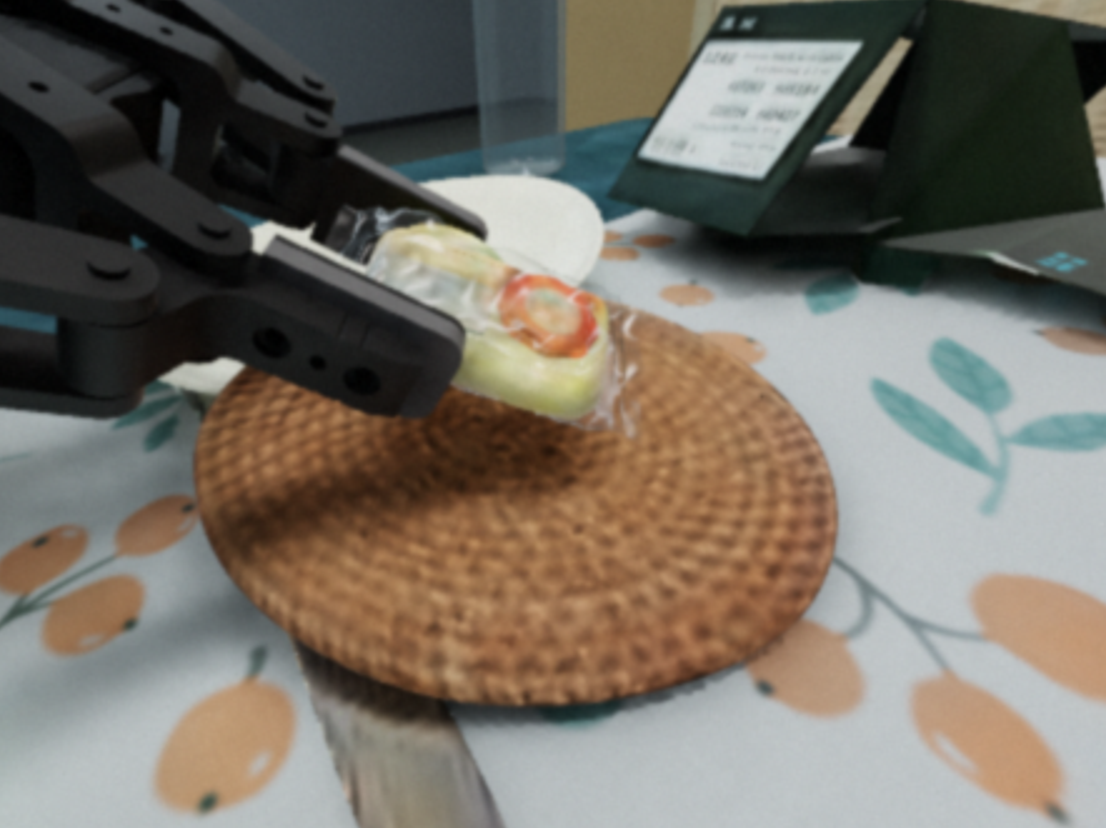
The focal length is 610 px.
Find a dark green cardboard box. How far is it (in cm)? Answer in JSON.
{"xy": [959, 156], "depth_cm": 26.0}
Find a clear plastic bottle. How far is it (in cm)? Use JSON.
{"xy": [521, 126], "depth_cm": 43.0}
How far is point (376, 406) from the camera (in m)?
0.109
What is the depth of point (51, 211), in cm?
9.4
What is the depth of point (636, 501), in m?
0.135
